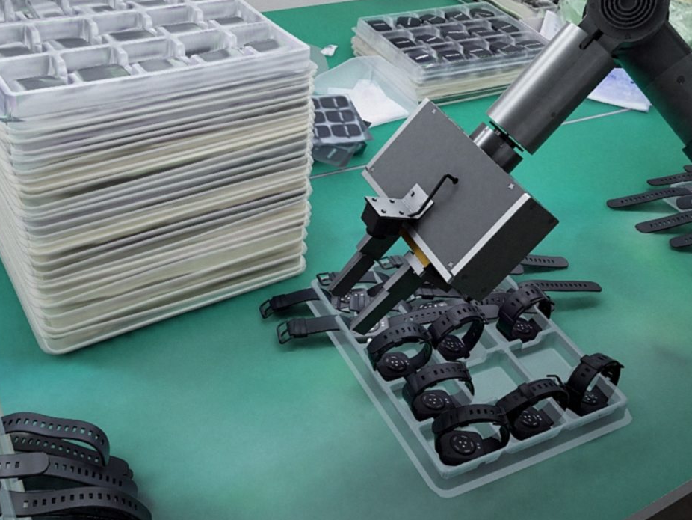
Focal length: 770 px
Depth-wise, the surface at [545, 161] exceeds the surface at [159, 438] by 46.5 centimetres.
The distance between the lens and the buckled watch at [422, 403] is 76.2 centimetres.
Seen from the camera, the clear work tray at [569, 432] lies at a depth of 74.6 centimetres.
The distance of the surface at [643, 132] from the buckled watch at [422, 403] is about 76.1 centimetres.
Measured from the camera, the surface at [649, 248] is 102.6 centimetres away.
